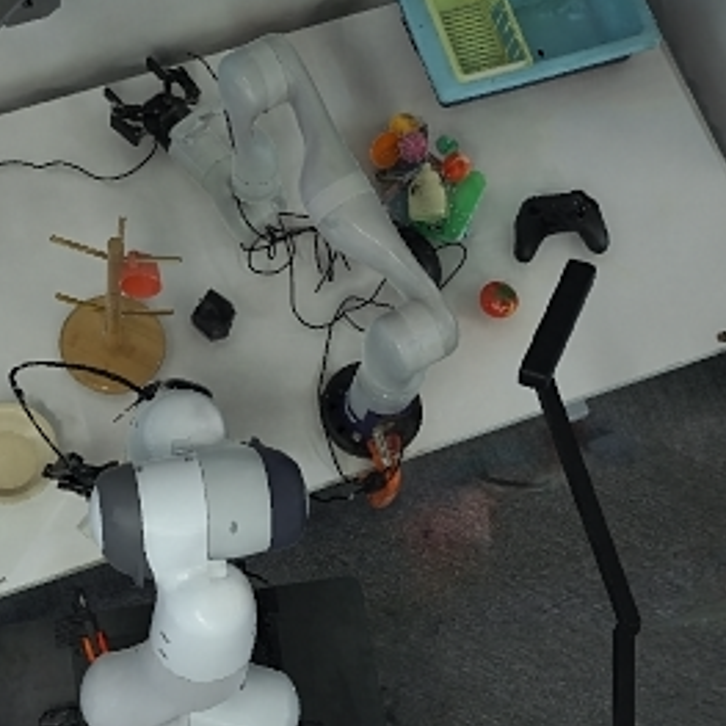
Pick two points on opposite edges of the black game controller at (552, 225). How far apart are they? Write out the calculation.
Physical size ≈ 14.7 cm
Edge pixels: (513, 230), (603, 220)
Size in pixels = √((603 - 513)² + (230 - 220)²) = 91 px
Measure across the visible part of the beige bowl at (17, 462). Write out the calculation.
Physical size ≈ 15.7 cm
Edge pixels: (4, 403), (4, 505)
Size in pixels = 505 - 403 = 102 px
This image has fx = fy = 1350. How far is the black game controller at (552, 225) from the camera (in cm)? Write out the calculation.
Depth = focal length · physical size / size in pixels = 1350 · 14.7 / 91 = 218.1 cm
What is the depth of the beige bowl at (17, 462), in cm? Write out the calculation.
Depth = focal length · physical size / size in pixels = 1350 · 15.7 / 102 = 207.8 cm
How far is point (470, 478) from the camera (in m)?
2.87
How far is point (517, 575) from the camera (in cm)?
282.4
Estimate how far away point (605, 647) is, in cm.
279.6
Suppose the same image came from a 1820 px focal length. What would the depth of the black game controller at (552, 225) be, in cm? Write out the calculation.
Depth = focal length · physical size / size in pixels = 1820 · 14.7 / 91 = 294.0 cm
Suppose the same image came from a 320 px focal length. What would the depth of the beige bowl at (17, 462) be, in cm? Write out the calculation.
Depth = focal length · physical size / size in pixels = 320 · 15.7 / 102 = 49.3 cm
